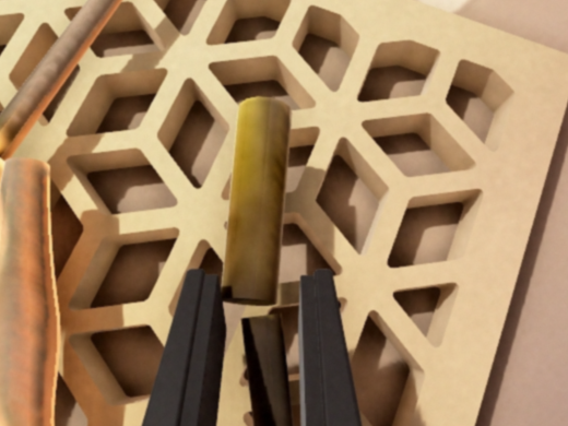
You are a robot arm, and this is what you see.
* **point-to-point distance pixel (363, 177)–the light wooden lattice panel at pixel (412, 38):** 5.1 cm
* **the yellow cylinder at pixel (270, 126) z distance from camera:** 11.7 cm
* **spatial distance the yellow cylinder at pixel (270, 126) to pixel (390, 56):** 7.5 cm
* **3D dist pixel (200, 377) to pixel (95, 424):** 6.6 cm
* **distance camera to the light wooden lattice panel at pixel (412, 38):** 15.9 cm
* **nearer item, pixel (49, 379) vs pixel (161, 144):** pixel (49, 379)
